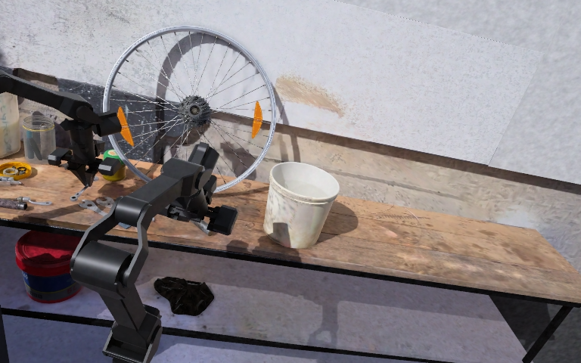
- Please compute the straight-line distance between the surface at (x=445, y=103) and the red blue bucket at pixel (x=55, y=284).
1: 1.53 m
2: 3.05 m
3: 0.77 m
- 1
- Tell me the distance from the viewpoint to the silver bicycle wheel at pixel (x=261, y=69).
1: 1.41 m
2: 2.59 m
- 1
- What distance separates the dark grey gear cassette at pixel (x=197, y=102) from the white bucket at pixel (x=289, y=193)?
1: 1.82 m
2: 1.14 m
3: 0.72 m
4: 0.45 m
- 4
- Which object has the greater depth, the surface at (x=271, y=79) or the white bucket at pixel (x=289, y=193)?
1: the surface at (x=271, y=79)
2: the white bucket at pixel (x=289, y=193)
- 1
